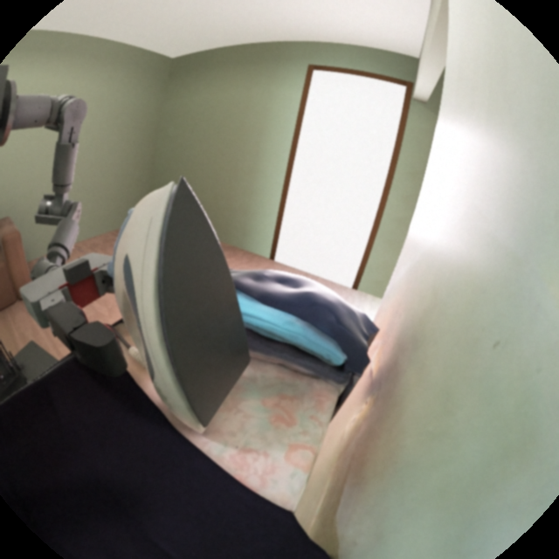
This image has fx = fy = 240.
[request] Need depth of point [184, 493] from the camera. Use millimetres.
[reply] Approximately 159 mm
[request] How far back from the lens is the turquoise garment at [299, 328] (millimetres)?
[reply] Approximately 335 mm
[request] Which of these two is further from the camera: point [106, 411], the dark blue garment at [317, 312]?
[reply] The dark blue garment at [317, 312]
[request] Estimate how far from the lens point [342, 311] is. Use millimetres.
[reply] Approximately 391 mm
